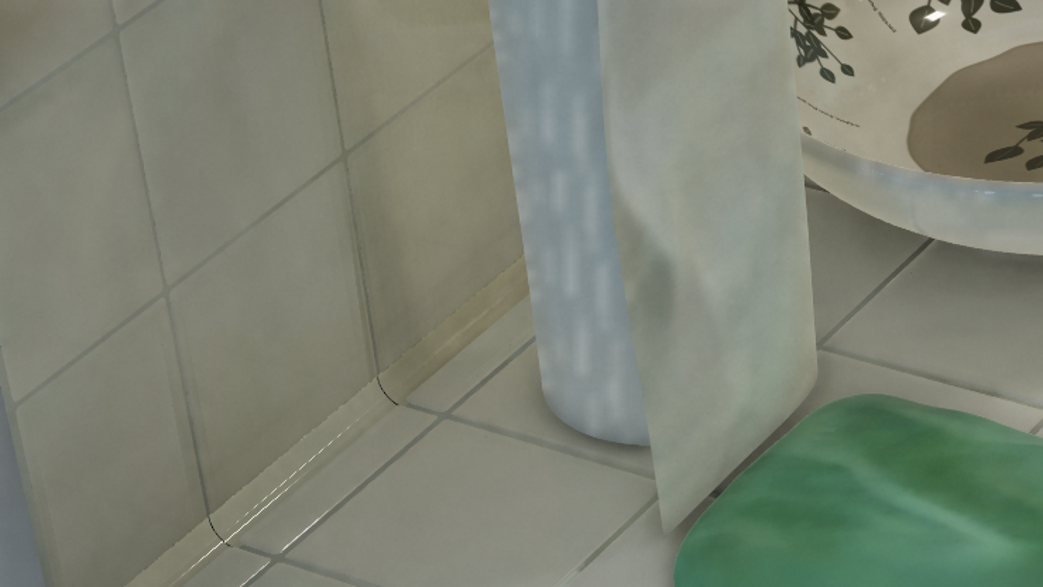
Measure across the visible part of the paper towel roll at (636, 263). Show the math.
Physical size ≈ 11.2 cm
Edges: (527, 274), (808, 247)
Size in the image = √((808 − 527)² + (274 − 247)²) = 282 px
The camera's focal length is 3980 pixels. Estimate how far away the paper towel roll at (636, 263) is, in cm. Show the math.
Distance from the camera = focal length × physical size / size in the image = 3980 × 11.2 / 282 = 158.1 cm
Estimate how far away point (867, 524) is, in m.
1.518
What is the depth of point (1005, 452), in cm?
154.9
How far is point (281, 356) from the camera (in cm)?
157.4
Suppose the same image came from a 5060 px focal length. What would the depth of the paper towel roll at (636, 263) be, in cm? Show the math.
Distance from the camera = focal length × physical size / size in the image = 5060 × 11.2 / 282 = 201.0 cm
